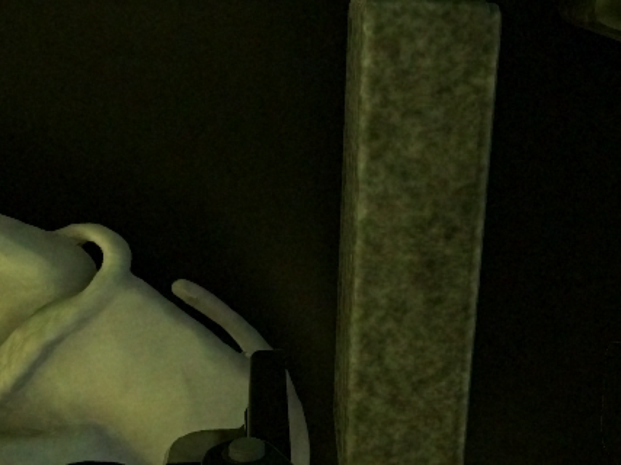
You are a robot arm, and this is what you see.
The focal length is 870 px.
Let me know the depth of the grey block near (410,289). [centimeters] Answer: I'd say 20.7 cm.
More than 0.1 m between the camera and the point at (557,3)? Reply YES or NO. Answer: YES
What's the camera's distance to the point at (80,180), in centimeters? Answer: Close to 25.3 cm.
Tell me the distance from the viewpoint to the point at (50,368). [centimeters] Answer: The camera is 22.3 cm from the point at (50,368).
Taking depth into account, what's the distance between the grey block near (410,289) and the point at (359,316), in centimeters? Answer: It comes to 1.4 cm.
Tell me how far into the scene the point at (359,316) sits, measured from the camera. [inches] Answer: It's 8.2 in away.
